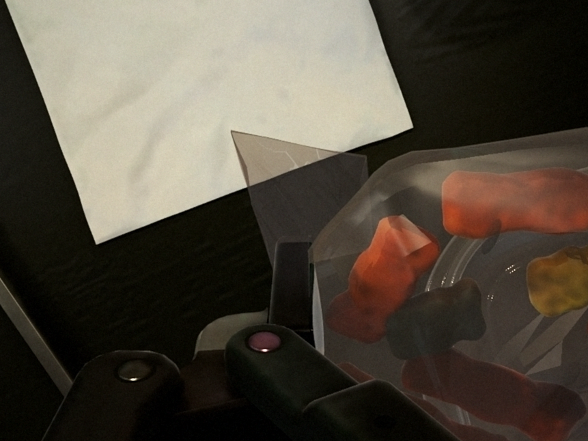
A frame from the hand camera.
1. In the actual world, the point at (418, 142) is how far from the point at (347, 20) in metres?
0.068 meters
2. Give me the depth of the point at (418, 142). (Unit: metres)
0.397 meters
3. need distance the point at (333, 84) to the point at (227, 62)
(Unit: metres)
0.053 meters
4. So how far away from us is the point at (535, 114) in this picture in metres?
0.396 meters
